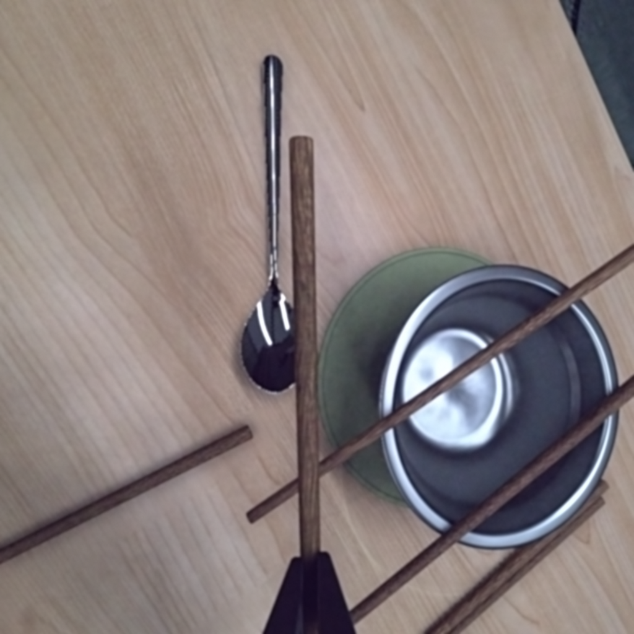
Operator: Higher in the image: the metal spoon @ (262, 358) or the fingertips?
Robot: The metal spoon @ (262, 358).
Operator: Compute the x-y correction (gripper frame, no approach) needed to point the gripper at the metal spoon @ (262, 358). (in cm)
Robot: Left 2.7 centimeters; up 2.7 centimeters.
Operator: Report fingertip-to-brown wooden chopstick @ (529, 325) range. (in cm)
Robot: 13.9 centimeters.
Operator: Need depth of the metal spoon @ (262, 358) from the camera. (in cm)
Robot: 18.7 centimeters.
